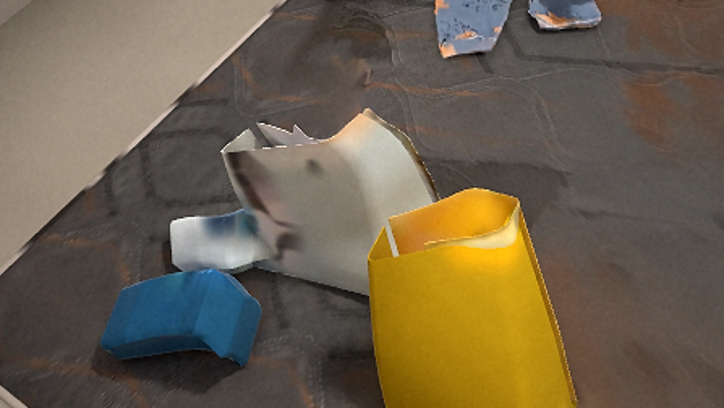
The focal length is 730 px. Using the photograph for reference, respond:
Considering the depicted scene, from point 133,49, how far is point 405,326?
5.609ft

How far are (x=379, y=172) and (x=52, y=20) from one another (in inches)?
72.50

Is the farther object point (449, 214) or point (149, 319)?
point (149, 319)

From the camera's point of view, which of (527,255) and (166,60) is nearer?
(527,255)

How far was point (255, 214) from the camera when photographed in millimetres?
1210

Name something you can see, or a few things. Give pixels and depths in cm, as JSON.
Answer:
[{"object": "yellow shopping bag", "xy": [467, 318], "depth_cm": 102.6}, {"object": "blue block", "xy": [208, 298], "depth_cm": 113.1}]

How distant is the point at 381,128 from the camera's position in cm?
107.2

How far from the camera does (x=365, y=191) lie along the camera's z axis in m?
1.107

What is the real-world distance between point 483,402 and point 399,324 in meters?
0.168

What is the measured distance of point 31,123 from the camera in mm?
2277

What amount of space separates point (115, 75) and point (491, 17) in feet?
4.246

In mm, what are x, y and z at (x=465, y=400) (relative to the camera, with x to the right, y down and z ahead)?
(152, 288, 1050)

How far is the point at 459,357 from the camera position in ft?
3.401

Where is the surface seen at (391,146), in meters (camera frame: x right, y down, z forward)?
(0.045, -0.086, 1.096)

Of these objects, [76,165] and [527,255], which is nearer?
[527,255]

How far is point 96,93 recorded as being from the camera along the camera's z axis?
2.317 metres

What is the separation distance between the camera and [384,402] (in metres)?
1.126

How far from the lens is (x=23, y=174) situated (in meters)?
2.177
